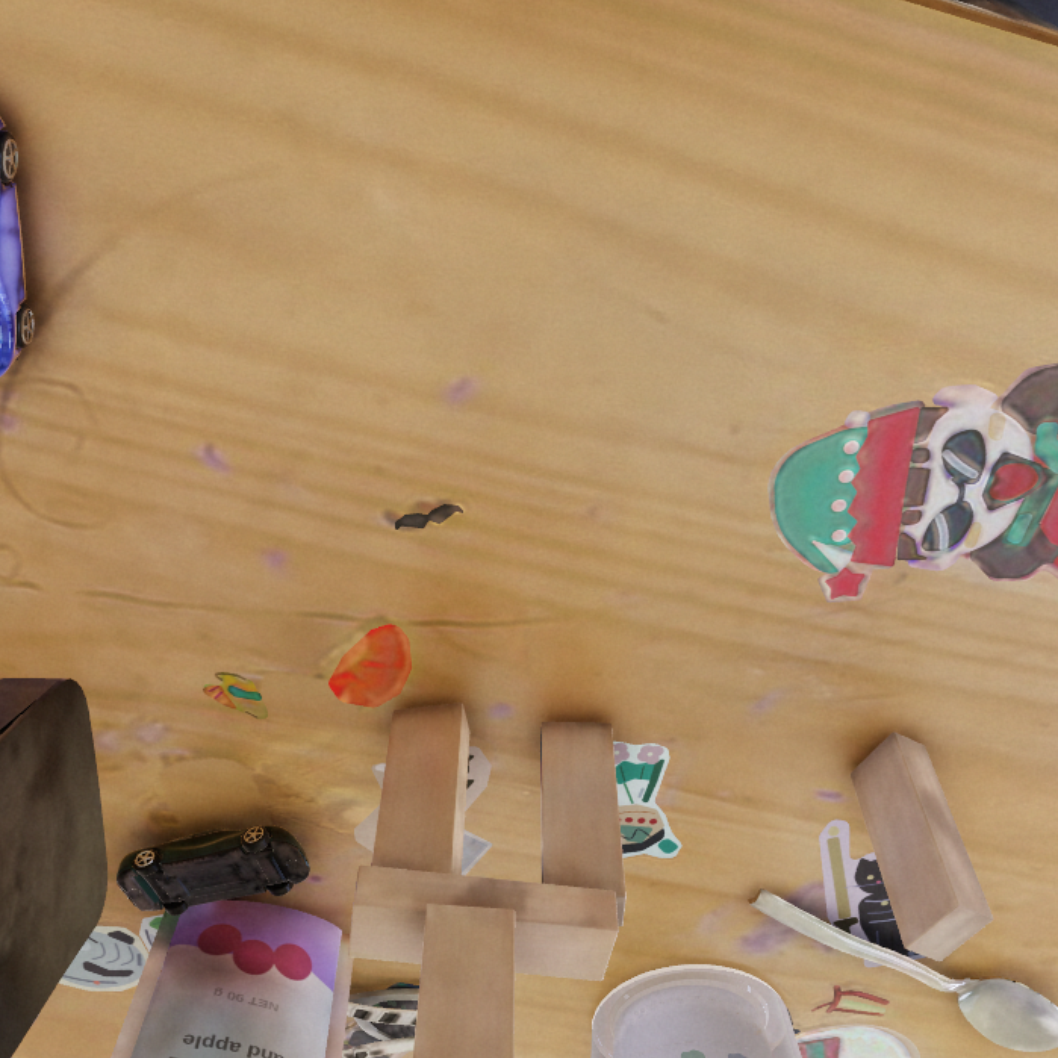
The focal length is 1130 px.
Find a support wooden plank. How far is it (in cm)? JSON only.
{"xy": [580, 772], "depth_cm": 37.4}
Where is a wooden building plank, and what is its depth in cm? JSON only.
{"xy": [931, 860], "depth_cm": 35.4}
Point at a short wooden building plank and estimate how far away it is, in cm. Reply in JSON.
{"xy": [482, 1022], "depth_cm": 28.3}
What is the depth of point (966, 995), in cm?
48.9
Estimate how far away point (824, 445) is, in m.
0.328
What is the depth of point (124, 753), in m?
0.405
